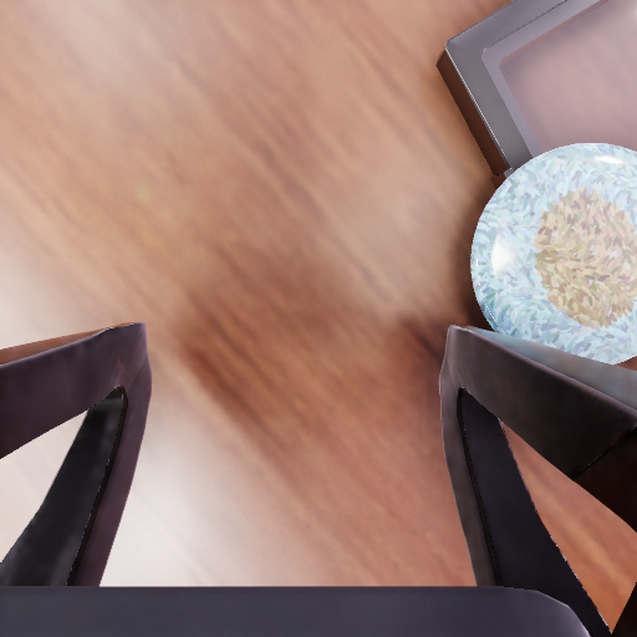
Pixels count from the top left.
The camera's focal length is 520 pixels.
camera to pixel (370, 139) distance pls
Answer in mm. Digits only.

111

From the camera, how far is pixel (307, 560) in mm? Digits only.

122

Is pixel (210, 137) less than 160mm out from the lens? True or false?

true

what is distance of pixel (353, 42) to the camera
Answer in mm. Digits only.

108

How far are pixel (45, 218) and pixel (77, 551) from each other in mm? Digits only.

72

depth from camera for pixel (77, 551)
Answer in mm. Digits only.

76

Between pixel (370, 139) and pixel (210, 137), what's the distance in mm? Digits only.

34

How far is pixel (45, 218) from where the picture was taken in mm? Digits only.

113

